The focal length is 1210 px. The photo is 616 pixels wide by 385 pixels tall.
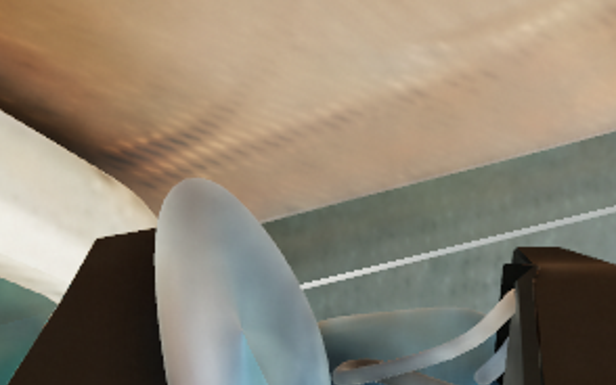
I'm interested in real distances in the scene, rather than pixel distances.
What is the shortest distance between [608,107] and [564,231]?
56 millimetres

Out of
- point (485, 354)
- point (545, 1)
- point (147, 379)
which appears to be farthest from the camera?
point (545, 1)

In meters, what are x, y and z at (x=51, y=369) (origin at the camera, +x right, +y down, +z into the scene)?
(-0.018, 0.012, 0.085)

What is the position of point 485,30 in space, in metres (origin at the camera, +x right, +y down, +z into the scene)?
(0.031, -0.028, 0.211)

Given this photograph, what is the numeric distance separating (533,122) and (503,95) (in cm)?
1.3

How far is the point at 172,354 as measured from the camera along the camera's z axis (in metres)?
0.08

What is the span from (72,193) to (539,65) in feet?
0.30

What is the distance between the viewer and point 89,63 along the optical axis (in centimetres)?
22.4

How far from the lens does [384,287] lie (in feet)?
1.02

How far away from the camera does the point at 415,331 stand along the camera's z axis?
0.11 m

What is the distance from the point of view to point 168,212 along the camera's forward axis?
0.09 m

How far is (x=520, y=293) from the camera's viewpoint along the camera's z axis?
0.09 meters

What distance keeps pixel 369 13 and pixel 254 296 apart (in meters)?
0.13

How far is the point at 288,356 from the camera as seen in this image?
0.09m

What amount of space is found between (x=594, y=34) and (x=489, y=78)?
23 mm

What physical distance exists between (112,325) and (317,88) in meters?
0.15

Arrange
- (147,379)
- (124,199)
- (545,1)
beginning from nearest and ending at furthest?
(147,379) → (545,1) → (124,199)

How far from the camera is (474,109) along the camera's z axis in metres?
0.24

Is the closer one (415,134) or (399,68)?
(399,68)

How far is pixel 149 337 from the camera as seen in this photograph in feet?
0.29

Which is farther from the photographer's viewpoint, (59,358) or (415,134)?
(415,134)

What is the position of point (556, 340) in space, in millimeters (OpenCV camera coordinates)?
(18, 11, 89)

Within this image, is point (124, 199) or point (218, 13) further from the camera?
point (124, 199)
